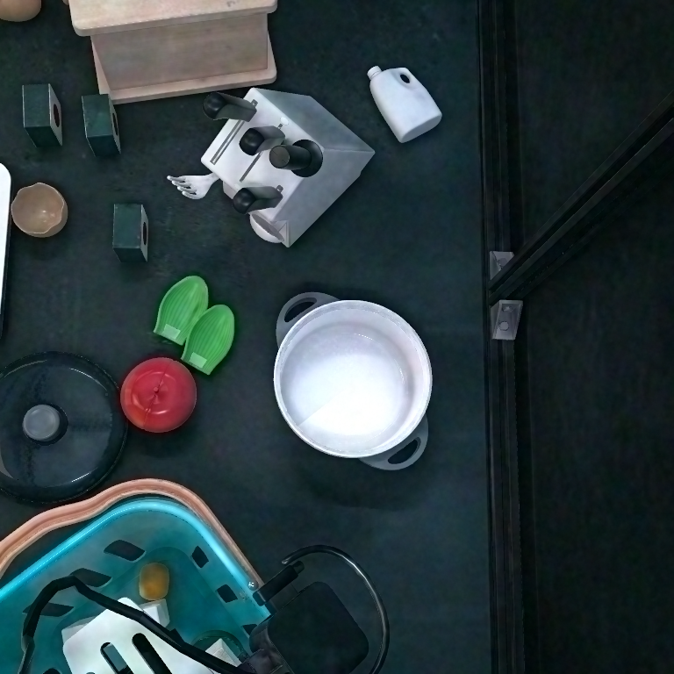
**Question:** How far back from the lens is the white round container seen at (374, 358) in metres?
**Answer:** About 0.651 m

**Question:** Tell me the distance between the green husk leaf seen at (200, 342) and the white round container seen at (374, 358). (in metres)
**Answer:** About 0.139 m

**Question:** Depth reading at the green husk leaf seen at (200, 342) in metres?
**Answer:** About 0.637 m

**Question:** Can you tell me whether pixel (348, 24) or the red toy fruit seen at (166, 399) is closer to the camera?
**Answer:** The red toy fruit seen at (166, 399)

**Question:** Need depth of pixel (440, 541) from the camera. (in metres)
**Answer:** About 0.627 m

